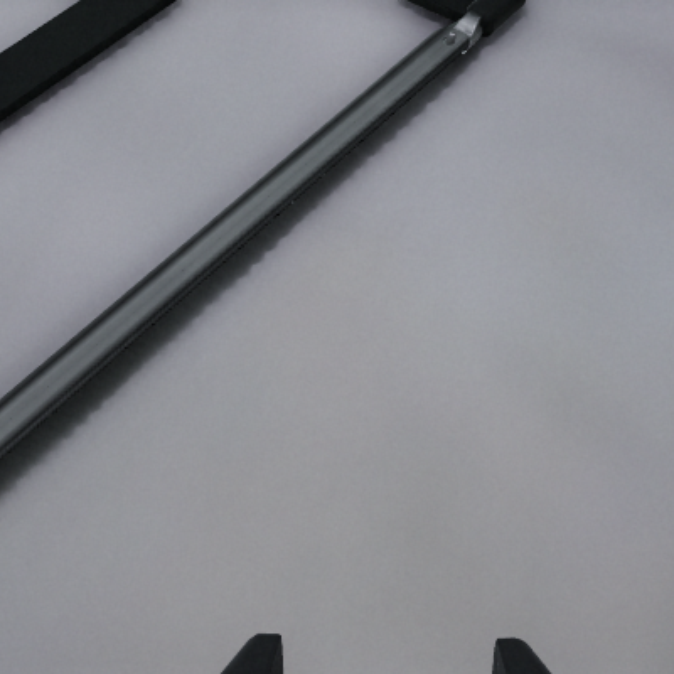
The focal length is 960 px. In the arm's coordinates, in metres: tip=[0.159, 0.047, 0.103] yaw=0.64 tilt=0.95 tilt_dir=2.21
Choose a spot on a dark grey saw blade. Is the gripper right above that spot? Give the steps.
Dark grey saw blade: pixel (10, 411)
Where the gripper would land: below the picture
Error right in the picture ~ -0.081 m
Error up in the picture ~ 0.068 m
Picture right, in the arm's axes = (cos(yaw), sin(yaw)) = (cos(0.64), sin(0.64)) = (0.802, 0.597)
Picture up, in the arm's axes = (-sin(yaw), cos(yaw)) = (-0.597, 0.802)
Move = error right * picture right + error up * picture up = -0.081 * (0.802, 0.597) + 0.068 * (-0.597, 0.802) = (-0.106, 0.006) m
Goal = tip + move = (0.159, 0.047) + (-0.106, 0.006) = (0.053, 0.053) m
Distance to move = sqrt((-0.106)**2 + 0.006**2) = 0.106 m
Lined up (within 0.02 m)? 0.106 >= 0.02, so no
